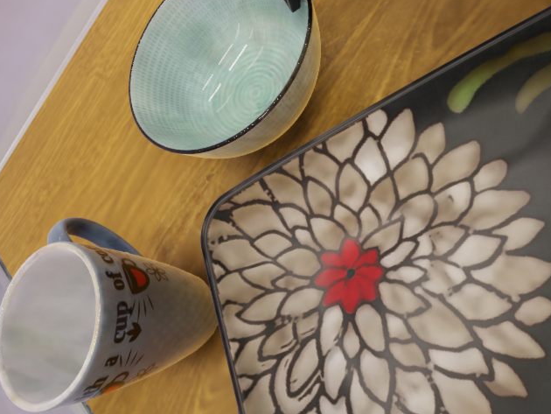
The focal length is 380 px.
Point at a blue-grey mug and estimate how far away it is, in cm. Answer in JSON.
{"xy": [94, 304], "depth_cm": 21.2}
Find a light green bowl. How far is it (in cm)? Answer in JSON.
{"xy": [213, 101], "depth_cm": 24.0}
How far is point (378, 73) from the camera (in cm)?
22.6
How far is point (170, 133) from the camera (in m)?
0.212
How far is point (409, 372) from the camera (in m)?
0.137
